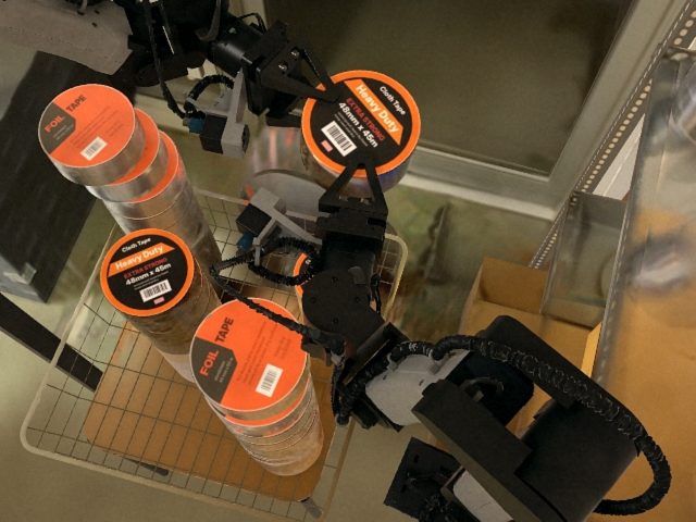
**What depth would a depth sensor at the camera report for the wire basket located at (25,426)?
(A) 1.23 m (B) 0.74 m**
(A) 1.23 m

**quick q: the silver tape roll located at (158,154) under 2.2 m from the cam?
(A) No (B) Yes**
(B) Yes

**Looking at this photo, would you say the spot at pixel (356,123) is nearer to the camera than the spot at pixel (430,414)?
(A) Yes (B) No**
(B) No

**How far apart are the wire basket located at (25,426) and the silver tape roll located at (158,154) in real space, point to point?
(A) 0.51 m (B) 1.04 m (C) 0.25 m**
(A) 0.51 m

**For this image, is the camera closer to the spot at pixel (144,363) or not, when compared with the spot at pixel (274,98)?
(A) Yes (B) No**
(B) No

